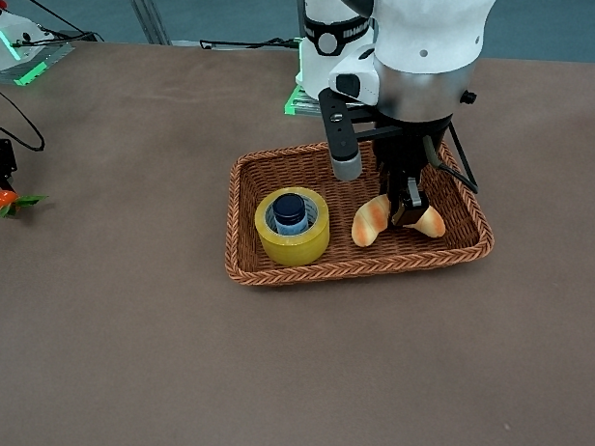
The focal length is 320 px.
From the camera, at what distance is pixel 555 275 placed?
1.441ft

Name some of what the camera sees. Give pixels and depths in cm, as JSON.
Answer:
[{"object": "yellow tape", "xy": [275, 249], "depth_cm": 45.0}, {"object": "orange carrot", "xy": [14, 202], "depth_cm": 57.9}, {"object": "croissant", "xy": [372, 211], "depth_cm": 45.4}]

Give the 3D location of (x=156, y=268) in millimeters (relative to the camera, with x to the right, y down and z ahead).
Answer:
(-229, 75, 511)

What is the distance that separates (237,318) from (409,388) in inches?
9.31

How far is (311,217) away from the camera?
1.689 feet

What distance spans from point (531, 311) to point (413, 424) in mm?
211

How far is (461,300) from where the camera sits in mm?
431

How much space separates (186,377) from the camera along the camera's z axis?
0.404 meters

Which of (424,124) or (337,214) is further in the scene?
(337,214)

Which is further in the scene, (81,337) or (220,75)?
(220,75)

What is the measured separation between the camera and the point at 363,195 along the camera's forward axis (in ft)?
1.806

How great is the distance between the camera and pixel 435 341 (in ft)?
1.321

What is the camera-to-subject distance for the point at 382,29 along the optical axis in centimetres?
28.0

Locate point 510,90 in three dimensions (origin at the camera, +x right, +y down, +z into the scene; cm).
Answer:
(43.3, -27.0, 68.6)

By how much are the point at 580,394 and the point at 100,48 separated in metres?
1.389

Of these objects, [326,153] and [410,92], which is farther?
[326,153]

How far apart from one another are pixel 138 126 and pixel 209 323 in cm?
54.3

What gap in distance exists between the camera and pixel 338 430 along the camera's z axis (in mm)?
354
